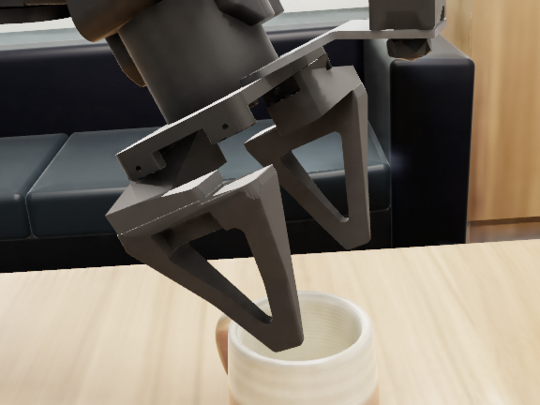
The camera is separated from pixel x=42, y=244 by 2.02 m.
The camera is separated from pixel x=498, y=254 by 0.65 m.
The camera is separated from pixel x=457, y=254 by 0.66 m.
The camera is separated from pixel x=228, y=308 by 0.32 m.
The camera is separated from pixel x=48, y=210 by 1.98 m.
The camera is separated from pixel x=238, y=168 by 2.04 m.
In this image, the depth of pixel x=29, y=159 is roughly 2.22 m.
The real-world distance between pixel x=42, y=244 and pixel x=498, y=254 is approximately 1.57 m.
